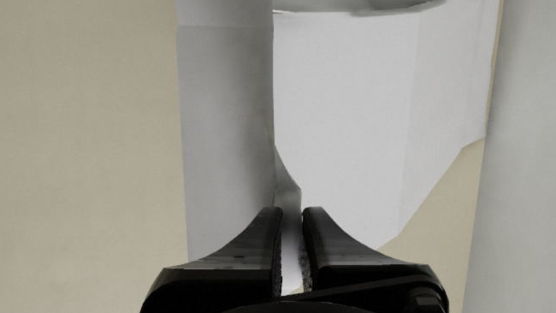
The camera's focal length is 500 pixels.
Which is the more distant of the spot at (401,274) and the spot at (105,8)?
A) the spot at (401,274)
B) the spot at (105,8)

B)

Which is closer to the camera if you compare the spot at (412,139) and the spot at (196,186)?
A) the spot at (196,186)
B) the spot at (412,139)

A)

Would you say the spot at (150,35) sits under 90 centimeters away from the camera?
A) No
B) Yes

B)

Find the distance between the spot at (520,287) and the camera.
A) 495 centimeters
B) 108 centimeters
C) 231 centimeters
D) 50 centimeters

D)

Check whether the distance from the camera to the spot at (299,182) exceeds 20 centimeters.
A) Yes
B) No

A)

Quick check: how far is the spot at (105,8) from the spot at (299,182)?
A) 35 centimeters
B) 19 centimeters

B)

